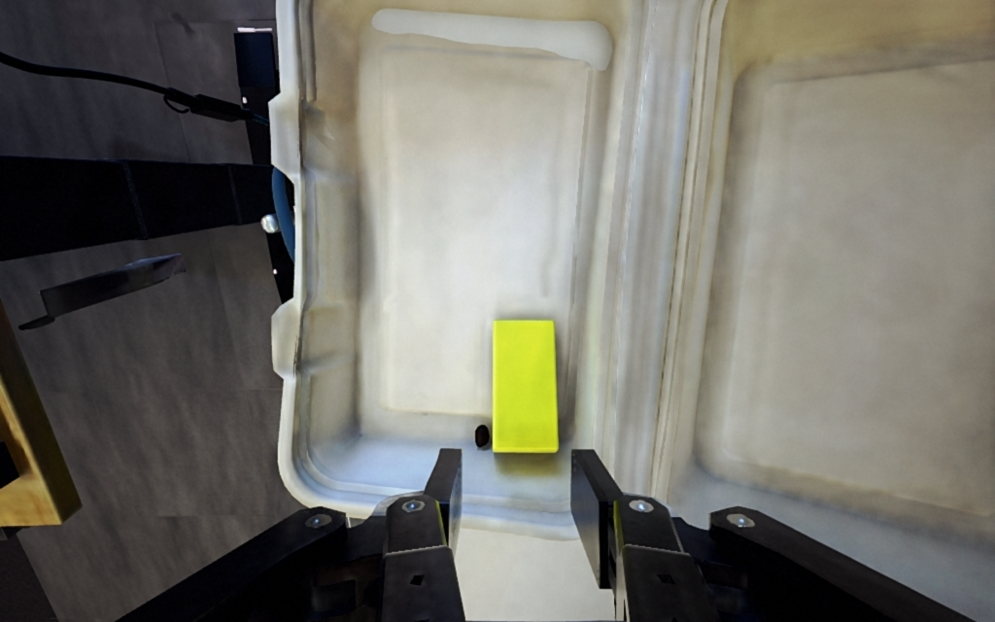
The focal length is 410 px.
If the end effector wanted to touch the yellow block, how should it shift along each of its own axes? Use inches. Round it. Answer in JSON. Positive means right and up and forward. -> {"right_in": 0, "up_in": 1, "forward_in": 2}
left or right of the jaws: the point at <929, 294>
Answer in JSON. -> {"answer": "right"}
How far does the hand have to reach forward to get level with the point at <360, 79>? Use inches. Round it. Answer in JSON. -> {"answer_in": 2}
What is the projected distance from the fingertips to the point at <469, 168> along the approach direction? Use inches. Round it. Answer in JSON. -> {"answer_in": 2}
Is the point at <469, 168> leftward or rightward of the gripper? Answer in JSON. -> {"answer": "left"}
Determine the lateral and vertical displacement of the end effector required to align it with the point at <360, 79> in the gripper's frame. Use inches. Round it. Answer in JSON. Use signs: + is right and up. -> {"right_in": -3, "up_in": 6}
